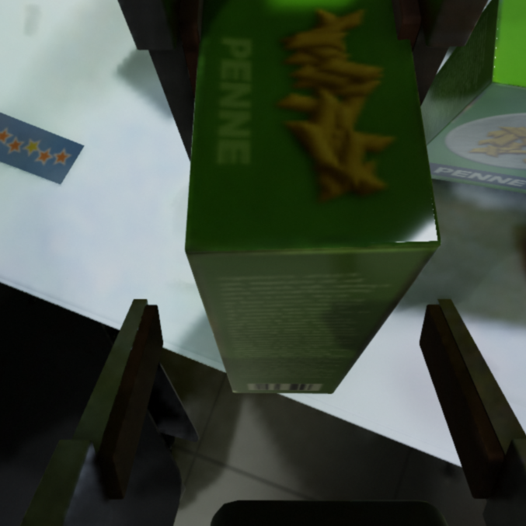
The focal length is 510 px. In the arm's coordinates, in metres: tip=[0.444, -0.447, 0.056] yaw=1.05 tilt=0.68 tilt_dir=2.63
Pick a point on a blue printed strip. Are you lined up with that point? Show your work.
Blue printed strip: pixel (30, 141)
Where the gripper would land if it went straight down: (285, 313)
Error right in the picture ~ -0.170 m
Error up in the picture ~ 0.111 m
Picture right, in the arm's axes = (cos(yaw), sin(yaw)) = (cos(1.05), sin(1.05)) = (0.498, 0.867)
Picture up, in the arm's axes = (-sin(yaw), cos(yaw)) = (-0.867, 0.498)
Move = error right * picture right + error up * picture up = -0.170 * (0.498, 0.867) + 0.111 * (-0.867, 0.498) = (-0.181, -0.092) m
Goal = tip + move = (0.444, -0.447) + (-0.181, -0.092) = (0.263, -0.539) m
Distance to move = sqrt((-0.181)**2 + (-0.092)**2) = 0.203 m
Lined up (within 0.02 m)? 0.203 >= 0.02, so no
